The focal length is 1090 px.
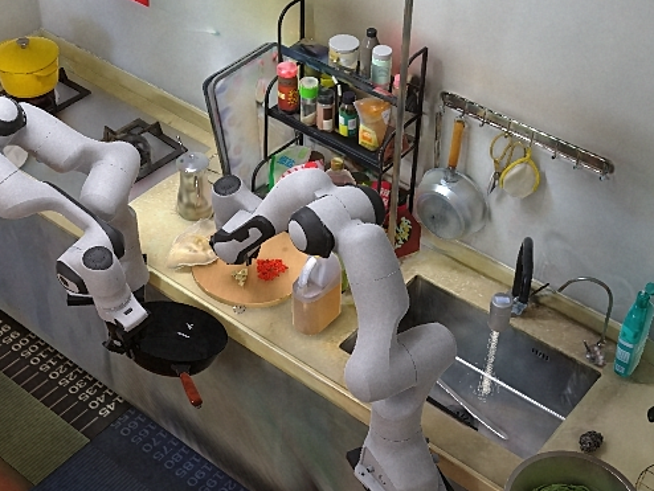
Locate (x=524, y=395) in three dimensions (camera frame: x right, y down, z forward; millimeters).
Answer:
(533, 402, 2977)

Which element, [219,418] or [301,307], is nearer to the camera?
[301,307]

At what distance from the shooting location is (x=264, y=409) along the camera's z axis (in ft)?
9.90

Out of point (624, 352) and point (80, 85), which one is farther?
point (80, 85)

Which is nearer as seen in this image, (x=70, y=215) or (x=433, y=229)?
(x=70, y=215)

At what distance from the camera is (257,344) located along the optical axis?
2814mm

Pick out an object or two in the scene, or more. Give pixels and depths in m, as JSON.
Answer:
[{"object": "black metal spice rack", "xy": [358, 154], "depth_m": 2.796}, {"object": "large plastic oil jug", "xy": [307, 316], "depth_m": 2.760}]

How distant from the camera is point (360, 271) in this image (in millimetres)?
2208

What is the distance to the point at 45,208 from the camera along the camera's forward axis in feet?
8.33

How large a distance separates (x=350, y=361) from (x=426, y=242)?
2.926 feet

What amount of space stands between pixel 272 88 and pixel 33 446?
4.710ft

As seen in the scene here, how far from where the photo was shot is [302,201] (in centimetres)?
232.5

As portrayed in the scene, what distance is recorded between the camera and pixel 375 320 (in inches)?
87.46

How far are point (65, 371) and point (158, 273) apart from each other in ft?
3.21

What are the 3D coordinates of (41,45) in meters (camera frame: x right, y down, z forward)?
(-0.915, -0.641, 3.446)

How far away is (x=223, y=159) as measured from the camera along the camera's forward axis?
9.835 ft

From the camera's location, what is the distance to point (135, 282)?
2882mm

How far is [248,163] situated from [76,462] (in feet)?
3.87
